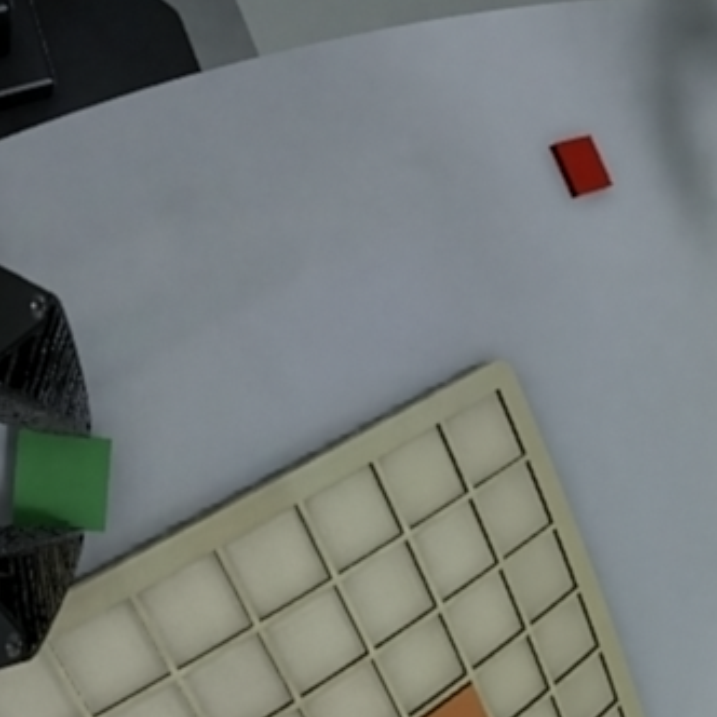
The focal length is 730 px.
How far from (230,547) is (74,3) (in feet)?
2.330

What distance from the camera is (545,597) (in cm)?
26.7

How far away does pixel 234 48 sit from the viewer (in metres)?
1.086

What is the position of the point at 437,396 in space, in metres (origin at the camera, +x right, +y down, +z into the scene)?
(0.028, 0.013, 0.255)

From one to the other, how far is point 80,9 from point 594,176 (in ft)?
2.075

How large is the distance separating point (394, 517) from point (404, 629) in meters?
0.039

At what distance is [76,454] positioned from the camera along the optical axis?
0.188m

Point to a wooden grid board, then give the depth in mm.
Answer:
(234, 629), 213 mm

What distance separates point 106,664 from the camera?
0.194 m

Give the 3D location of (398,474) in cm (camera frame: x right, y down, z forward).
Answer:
(1.4, 4.0, 24.7)

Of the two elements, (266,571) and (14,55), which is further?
(14,55)

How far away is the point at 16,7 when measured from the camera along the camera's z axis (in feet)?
2.082

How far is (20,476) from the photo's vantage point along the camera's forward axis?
18.0 centimetres

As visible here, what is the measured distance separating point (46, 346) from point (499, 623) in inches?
7.53

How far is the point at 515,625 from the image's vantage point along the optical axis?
259 millimetres

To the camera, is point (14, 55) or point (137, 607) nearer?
point (137, 607)

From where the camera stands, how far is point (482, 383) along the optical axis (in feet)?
0.868
